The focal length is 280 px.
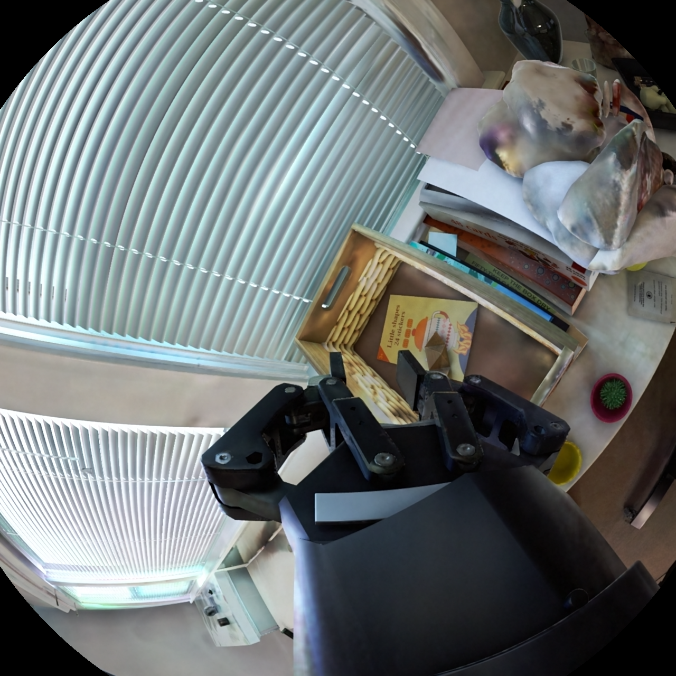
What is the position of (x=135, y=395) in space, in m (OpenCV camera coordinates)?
(-0.310, 0.088, 0.348)

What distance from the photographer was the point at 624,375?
223 millimetres

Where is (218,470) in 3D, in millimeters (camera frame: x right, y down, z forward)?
(-35, 39, 71)

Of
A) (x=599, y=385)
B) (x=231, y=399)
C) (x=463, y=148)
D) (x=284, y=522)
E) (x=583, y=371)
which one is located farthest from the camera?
(x=231, y=399)

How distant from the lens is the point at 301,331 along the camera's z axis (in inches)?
15.76

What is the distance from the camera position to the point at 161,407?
38.7 cm

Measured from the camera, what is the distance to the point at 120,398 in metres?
0.333

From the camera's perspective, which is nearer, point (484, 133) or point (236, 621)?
point (484, 133)

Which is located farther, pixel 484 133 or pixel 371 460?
pixel 484 133

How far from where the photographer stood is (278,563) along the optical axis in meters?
0.977

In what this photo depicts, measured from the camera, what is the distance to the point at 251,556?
1.099 m

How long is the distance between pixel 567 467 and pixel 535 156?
381 millimetres

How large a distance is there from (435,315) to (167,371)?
0.397 meters

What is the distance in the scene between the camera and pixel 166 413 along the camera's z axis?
0.398 m

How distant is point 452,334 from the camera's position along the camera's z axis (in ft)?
1.152

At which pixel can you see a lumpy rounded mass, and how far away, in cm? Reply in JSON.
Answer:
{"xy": [548, 99], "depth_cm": 15.0}

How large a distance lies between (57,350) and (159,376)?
16.7 centimetres

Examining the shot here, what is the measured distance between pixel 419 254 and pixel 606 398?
0.294m
